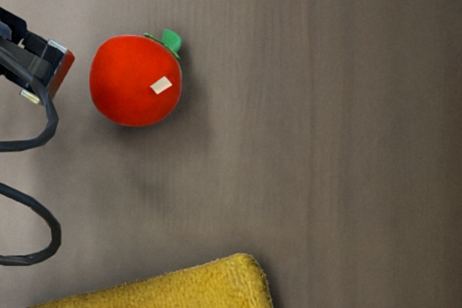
[INFO] the red tomato toy real width: 50 mm
[INFO] the red tomato toy z distance from camera: 1099 mm
